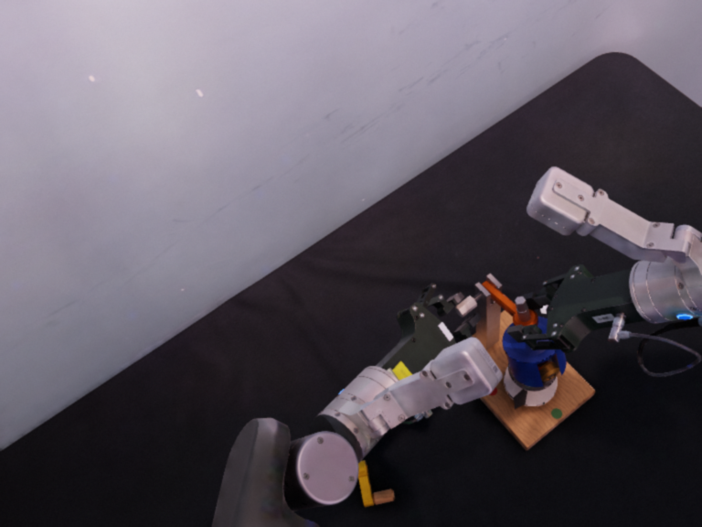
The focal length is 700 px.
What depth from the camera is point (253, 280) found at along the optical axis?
3.410ft

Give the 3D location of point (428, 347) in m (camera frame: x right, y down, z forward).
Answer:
(0.078, 0.085, 0.704)

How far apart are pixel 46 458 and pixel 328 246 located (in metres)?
0.489

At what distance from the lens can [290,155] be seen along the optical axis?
0.880m

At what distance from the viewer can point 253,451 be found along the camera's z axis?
0.555 metres

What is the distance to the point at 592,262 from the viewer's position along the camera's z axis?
0.953 metres

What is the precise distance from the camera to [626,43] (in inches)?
46.23

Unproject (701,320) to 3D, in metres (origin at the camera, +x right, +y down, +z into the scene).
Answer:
(0.307, 0.050, 0.609)

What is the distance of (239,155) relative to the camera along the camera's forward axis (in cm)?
82.6

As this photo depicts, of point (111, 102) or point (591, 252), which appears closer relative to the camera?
point (111, 102)

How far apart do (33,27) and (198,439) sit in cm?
56.0

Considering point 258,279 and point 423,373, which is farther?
point 258,279

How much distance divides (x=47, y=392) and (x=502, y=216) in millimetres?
679

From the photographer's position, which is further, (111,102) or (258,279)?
(258,279)

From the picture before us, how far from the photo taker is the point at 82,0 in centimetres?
58.1

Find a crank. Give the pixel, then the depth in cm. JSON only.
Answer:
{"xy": [365, 483], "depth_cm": 85.0}

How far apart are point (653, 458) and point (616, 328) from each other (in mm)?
307

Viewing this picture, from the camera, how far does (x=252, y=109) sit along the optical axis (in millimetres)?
784
